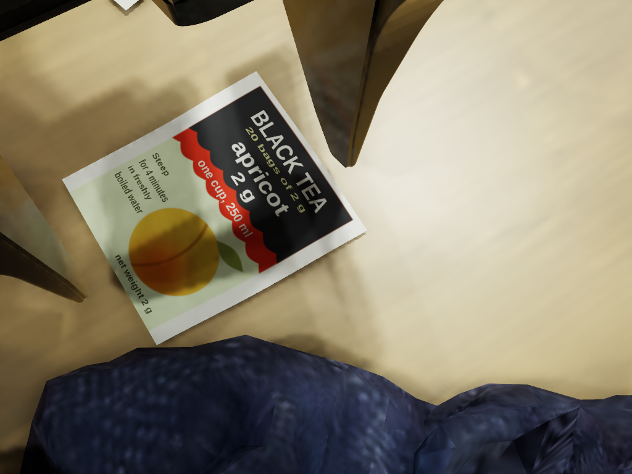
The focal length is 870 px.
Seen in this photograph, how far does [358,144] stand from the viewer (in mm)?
217

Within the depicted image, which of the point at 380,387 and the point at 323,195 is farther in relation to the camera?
the point at 323,195

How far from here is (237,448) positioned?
212 mm

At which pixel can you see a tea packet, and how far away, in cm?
[199, 245], 24.1 cm

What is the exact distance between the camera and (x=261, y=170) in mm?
247

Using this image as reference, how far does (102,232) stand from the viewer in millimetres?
242

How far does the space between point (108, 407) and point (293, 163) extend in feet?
0.28

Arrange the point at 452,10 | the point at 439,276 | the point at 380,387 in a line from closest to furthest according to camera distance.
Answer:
the point at 380,387 < the point at 439,276 < the point at 452,10

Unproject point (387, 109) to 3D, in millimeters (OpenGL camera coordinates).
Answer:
(21, 38, -256)

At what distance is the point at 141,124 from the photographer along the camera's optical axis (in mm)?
252

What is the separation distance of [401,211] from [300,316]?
0.04 metres

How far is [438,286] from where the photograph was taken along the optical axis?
0.24m

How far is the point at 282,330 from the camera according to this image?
0.24 meters

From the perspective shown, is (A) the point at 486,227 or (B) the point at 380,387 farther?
(A) the point at 486,227

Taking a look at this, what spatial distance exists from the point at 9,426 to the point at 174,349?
5.4 centimetres

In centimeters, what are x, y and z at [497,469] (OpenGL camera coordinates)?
(4.4, -5.7, -21.1)

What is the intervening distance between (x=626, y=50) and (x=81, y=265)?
17.3 cm

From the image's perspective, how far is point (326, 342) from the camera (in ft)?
0.78
